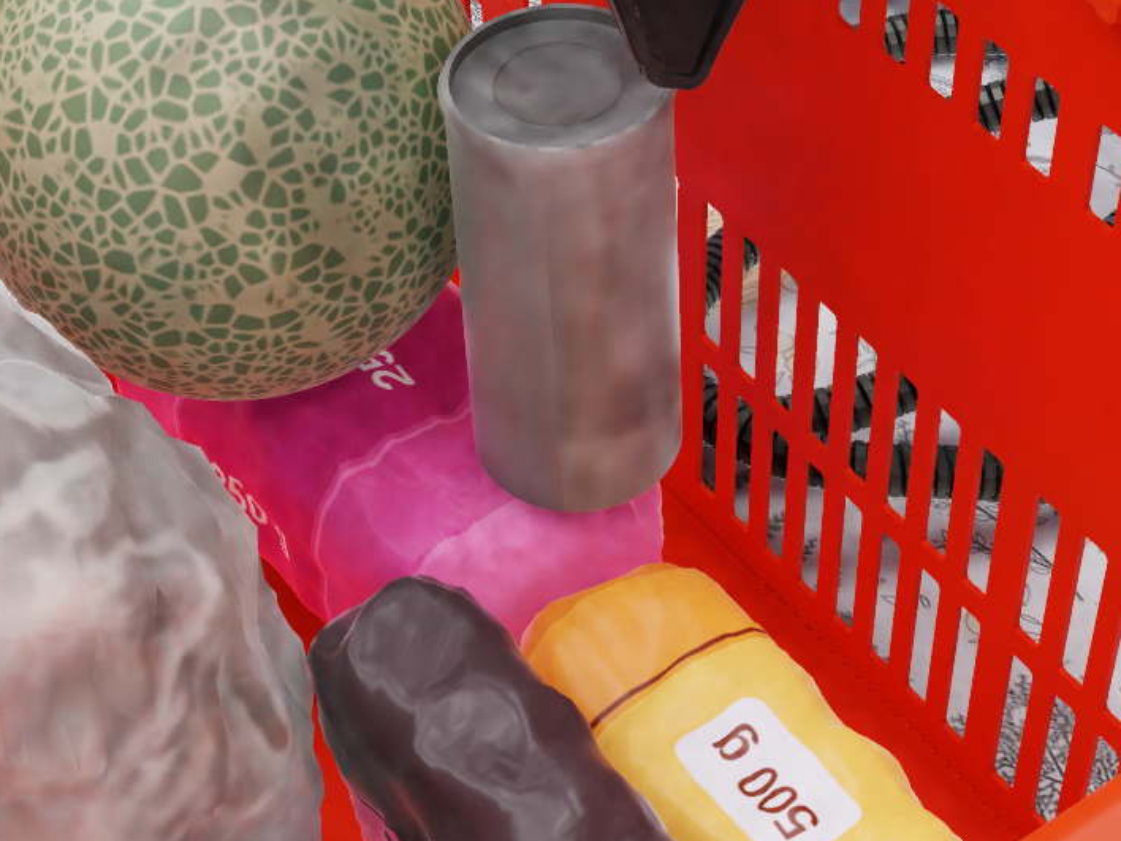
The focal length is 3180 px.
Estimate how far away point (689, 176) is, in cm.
76.1
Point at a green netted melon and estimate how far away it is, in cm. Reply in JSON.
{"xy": [293, 217], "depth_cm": 70.3}
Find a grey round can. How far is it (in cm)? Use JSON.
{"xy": [566, 95], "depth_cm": 68.7}
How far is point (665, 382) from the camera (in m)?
0.732
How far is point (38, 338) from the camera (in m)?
0.649
